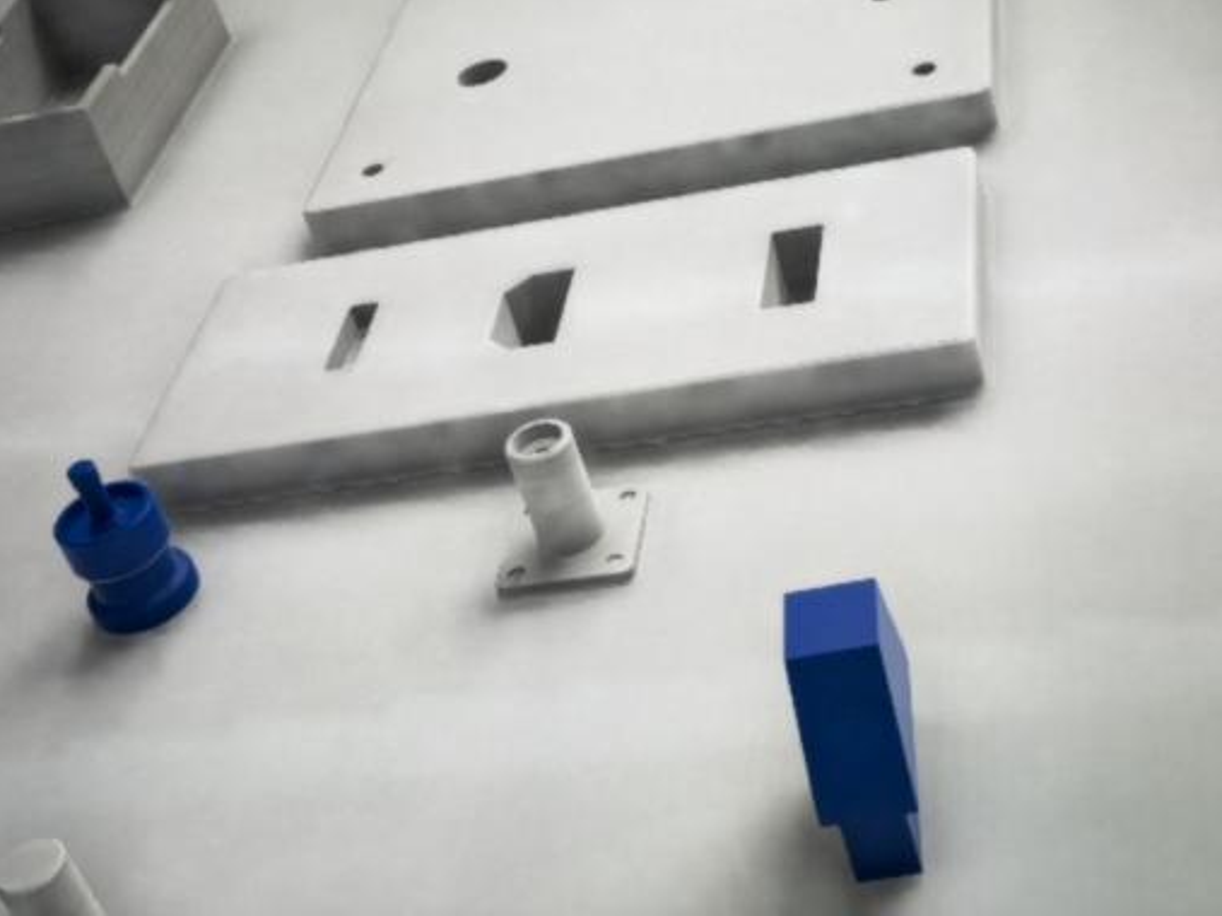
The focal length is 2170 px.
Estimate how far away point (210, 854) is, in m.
0.24
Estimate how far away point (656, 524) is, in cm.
26.7
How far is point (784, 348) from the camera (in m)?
0.28
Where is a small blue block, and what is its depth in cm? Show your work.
Position in the image: (866, 748)
Endpoints: (832, 586), (884, 879)
Span in the image = √((884 - 832)² + (879 - 586)²) = 298 px
Physical span ≈ 2.9 cm
Distance from the camera = focal length × physical span / span in the image = 2170 × 2.9 / 298 = 21.1 cm
